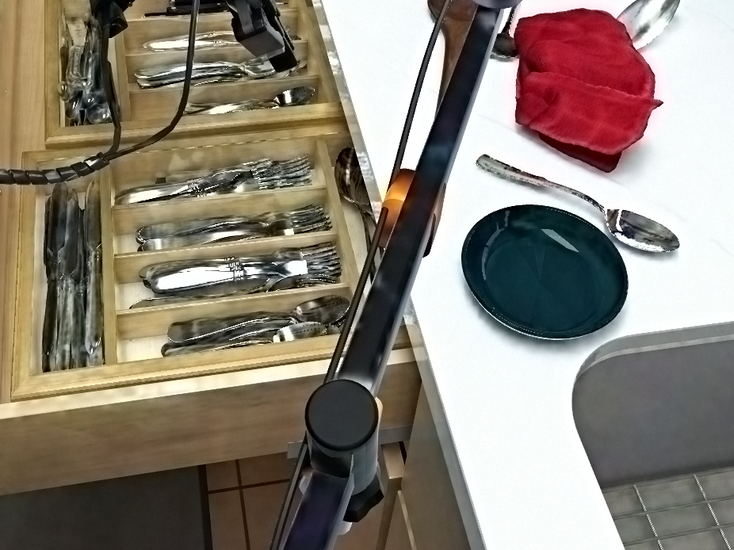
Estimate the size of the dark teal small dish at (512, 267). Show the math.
Actual span ≈ 12.8 cm
Edges: (463, 245), (626, 299)
Span in the image = sqrt((626 - 463)^2 + (299 - 245)^2) = 172 px
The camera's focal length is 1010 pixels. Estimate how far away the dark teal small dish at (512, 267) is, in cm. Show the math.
Distance from the camera = focal length * actual span / span in the image = 1010 * 12.8 / 172 = 75.2 cm
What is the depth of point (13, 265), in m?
1.038
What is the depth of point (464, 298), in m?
0.785
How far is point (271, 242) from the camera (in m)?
1.014
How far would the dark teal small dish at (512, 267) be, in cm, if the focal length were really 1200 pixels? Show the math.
Distance from the camera = focal length * actual span / span in the image = 1200 * 12.8 / 172 = 89.3 cm
